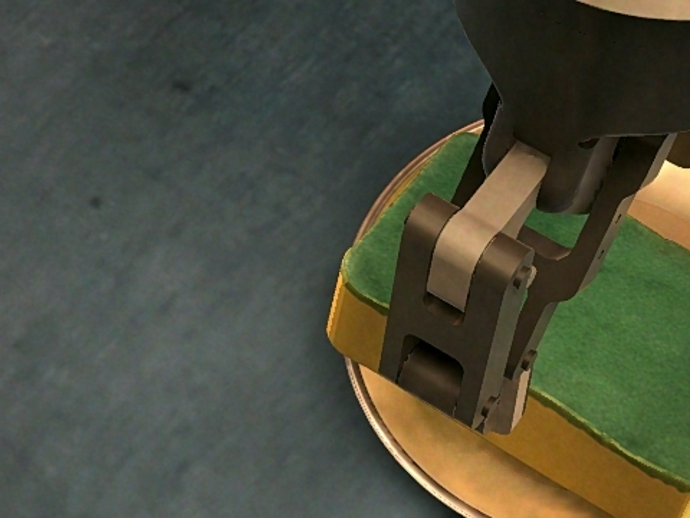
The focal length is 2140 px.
Question: Does the gap between the lens and the spot at (414, 9) exceed 50 cm? Yes or no?
Answer: Yes

Question: I need the actual distance from the spot at (598, 356) to the spot at (220, 416), not the on-screen one. (in centimetres) Leave out the unit.
Answer: 10.5

Question: is the camera less than 26 cm away from the spot at (400, 150)
Yes or no?
Answer: No

